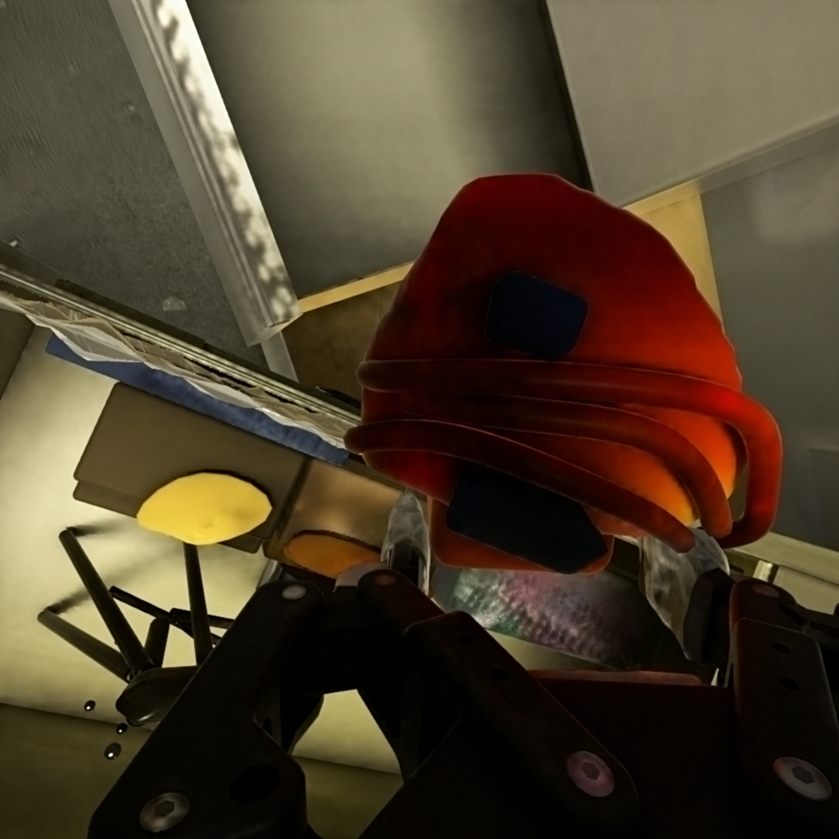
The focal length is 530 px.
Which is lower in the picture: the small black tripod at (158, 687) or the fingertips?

the small black tripod at (158, 687)

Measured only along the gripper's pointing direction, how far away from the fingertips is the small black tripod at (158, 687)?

45 millimetres

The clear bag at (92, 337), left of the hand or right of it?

left

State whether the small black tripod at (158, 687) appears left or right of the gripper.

left

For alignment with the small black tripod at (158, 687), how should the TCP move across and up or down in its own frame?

157 millimetres to the left / 110 millimetres down

